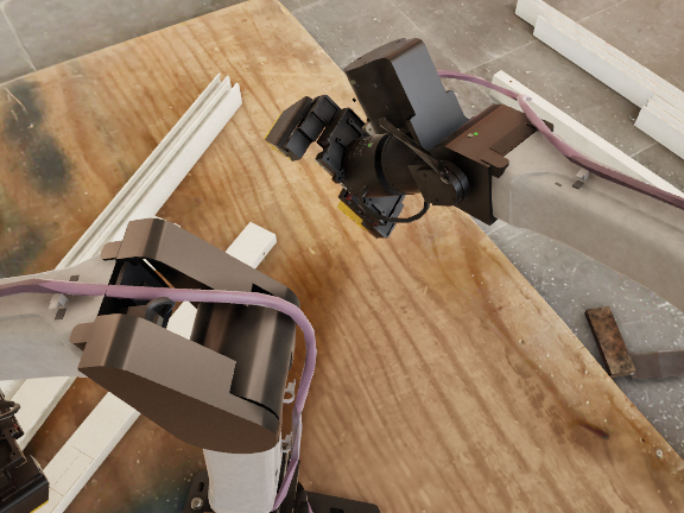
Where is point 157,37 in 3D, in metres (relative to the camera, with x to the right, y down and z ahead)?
(-0.301, -0.358, 1.192)

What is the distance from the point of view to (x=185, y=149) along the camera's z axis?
99.8 centimetres

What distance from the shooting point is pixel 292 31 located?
1.200 metres

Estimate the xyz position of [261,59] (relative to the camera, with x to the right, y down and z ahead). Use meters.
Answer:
(-0.128, -0.315, 1.160)

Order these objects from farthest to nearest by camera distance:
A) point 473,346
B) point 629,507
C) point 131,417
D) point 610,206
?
point 473,346
point 131,417
point 629,507
point 610,206

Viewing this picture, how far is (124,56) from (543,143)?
85.4 cm

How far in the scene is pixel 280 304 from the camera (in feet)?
1.382

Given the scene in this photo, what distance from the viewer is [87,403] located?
0.832m

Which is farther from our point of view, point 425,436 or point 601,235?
point 425,436

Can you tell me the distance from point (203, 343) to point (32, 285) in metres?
0.095

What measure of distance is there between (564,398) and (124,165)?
0.672 m

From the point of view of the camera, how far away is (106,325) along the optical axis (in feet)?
1.198

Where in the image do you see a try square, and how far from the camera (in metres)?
(625, 363), 0.863 metres

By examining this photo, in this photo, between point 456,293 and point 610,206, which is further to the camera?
point 456,293

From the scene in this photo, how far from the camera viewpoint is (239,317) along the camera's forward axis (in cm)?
42.1

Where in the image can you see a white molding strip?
(149, 200)

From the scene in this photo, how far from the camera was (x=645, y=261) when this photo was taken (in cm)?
44.9

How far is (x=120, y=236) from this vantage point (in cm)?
92.5

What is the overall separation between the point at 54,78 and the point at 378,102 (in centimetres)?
75.2
